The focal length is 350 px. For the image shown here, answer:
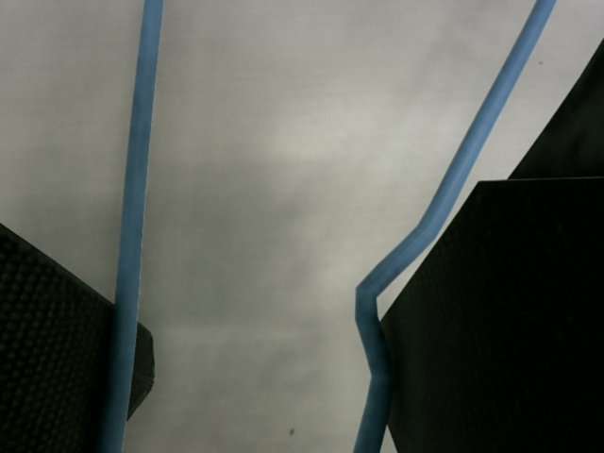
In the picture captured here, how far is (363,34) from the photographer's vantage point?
0.424ft

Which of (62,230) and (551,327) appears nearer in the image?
(551,327)

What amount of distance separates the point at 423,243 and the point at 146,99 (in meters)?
0.065

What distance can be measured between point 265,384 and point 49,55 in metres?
0.131

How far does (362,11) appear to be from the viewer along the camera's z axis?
131 mm

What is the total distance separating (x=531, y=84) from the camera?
0.425 ft

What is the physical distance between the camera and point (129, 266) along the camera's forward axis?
0.067 meters

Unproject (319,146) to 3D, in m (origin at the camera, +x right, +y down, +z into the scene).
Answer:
(0.006, -0.027, 0.120)

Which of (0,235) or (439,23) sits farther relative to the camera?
(439,23)

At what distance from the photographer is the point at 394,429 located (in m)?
0.064

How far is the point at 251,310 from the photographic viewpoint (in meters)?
0.108

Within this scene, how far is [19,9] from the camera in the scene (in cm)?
12.2

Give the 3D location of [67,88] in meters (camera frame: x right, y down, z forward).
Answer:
(-0.079, -0.046, 0.118)

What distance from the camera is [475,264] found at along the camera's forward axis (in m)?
0.035

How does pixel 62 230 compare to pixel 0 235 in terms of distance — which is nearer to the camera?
pixel 0 235

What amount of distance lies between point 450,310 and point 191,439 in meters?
0.093

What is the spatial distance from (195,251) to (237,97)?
5.5 cm
